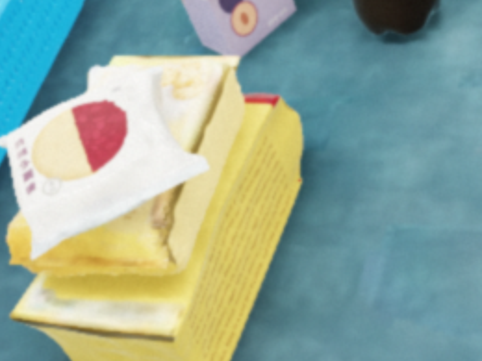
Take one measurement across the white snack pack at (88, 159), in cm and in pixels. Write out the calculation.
Real size ≈ 8.0 cm
Opposite edges: (16, 196), (166, 121)
Size in pixels = √((166 − 16)² + (196 − 121)²) = 168 px
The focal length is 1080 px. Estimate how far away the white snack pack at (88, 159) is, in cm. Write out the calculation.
Depth = focal length × real size ÷ size in pixels = 1080 × 8.0 ÷ 168 = 51.4 cm
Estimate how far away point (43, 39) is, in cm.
81.0
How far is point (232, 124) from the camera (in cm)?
60.0
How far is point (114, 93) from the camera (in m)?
0.55
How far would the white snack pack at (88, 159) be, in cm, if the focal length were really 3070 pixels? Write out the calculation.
Depth = focal length × real size ÷ size in pixels = 3070 × 8.0 ÷ 168 = 146.2 cm
